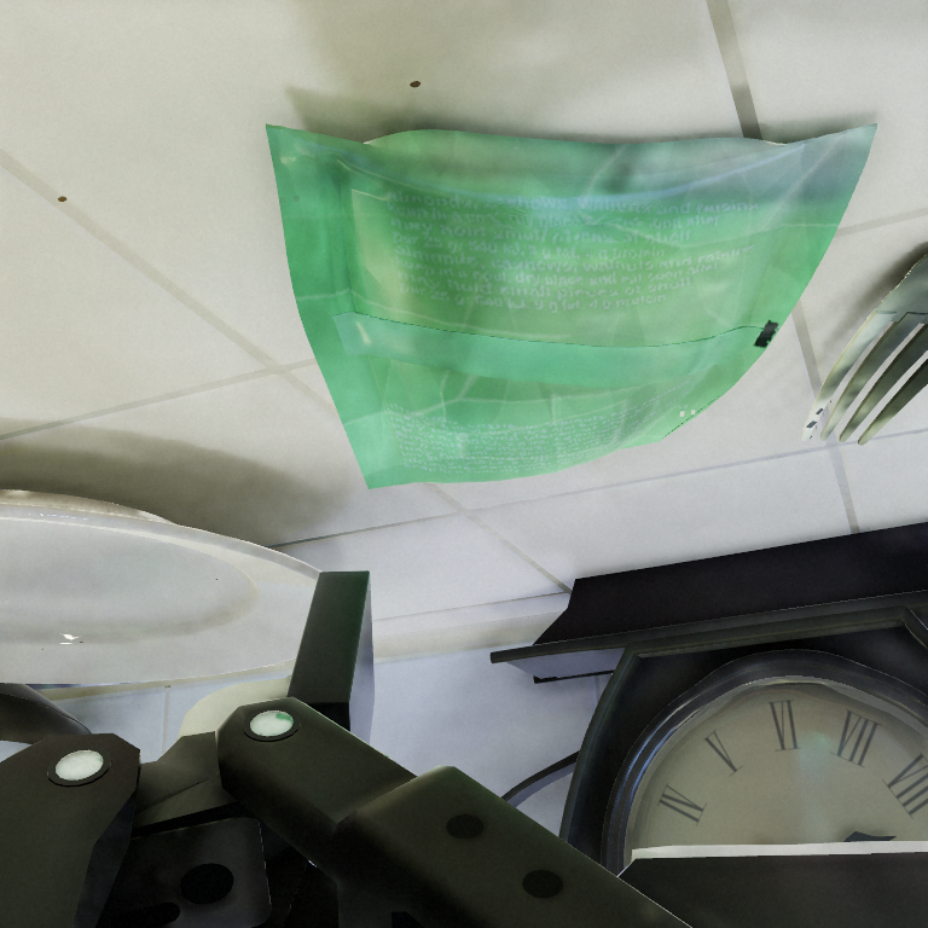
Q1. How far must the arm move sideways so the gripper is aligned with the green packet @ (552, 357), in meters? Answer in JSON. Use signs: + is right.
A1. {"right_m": -0.013}

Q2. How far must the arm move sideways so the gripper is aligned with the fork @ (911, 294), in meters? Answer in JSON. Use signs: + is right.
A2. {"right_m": 0.061}

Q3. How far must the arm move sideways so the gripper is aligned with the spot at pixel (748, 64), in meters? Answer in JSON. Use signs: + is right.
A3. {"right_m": 0.014}

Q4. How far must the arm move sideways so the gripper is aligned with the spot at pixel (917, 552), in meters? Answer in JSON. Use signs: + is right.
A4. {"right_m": 0.130}

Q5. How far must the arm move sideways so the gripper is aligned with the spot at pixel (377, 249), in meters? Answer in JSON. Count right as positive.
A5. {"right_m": -0.042}

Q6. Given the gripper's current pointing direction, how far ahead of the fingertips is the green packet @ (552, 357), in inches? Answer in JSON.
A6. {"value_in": 1.0}

